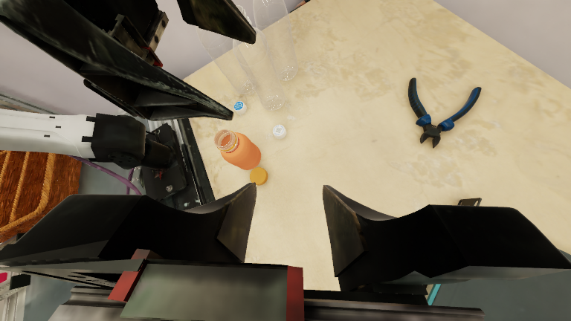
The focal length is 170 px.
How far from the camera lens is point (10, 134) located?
0.230m

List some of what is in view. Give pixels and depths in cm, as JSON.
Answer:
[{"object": "clear bottle", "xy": [260, 72], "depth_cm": 30.1}, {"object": "orange bottle", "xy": [250, 155], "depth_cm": 33.5}]

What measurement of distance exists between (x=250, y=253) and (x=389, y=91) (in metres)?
0.451

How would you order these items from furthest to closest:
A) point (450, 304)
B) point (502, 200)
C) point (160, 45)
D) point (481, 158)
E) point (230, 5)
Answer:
point (160, 45) → point (481, 158) → point (502, 200) → point (450, 304) → point (230, 5)

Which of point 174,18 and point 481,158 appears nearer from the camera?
point 481,158

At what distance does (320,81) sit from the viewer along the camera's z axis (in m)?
0.415

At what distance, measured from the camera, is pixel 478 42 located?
13.95 inches

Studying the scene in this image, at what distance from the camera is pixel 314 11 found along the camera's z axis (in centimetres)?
48.8

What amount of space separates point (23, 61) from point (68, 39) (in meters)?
0.602

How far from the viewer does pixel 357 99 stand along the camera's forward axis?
1.244 ft

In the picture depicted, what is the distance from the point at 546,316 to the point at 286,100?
50.8 cm

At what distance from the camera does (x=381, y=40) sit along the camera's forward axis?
0.409 meters

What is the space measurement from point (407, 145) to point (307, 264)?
0.298 m

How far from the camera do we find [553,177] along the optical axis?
0.266 meters

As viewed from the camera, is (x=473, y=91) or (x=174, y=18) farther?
(x=174, y=18)

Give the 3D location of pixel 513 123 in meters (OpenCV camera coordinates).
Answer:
(0.407, -0.066, 0.299)

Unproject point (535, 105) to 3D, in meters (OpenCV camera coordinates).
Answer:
(0.447, -0.098, 0.299)

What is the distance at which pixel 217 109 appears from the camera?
15.1 centimetres
